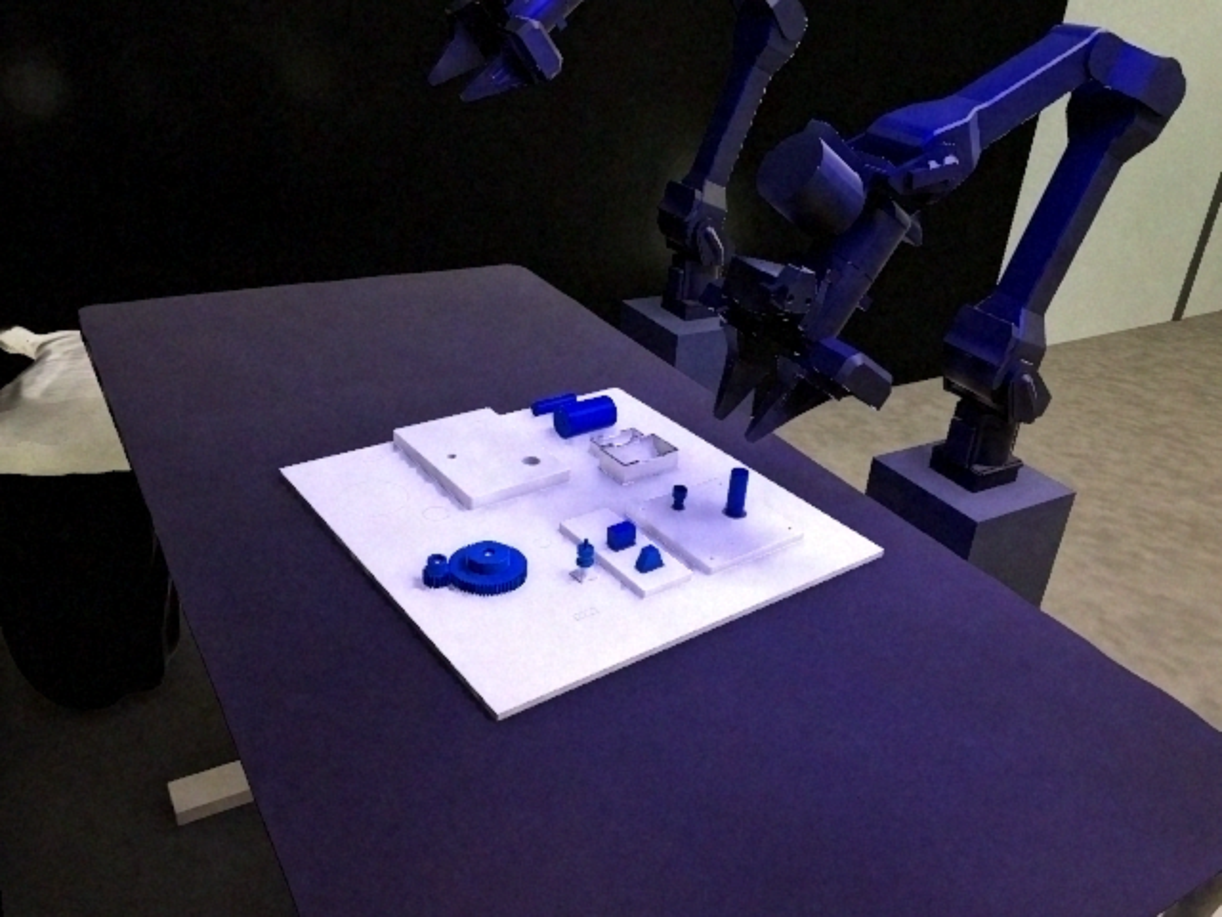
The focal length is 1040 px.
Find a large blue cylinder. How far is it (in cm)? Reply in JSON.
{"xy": [592, 421], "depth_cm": 102.7}
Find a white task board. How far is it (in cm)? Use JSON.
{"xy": [617, 610], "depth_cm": 78.4}
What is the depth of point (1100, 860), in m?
0.61
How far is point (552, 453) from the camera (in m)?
1.00
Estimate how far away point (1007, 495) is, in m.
1.00
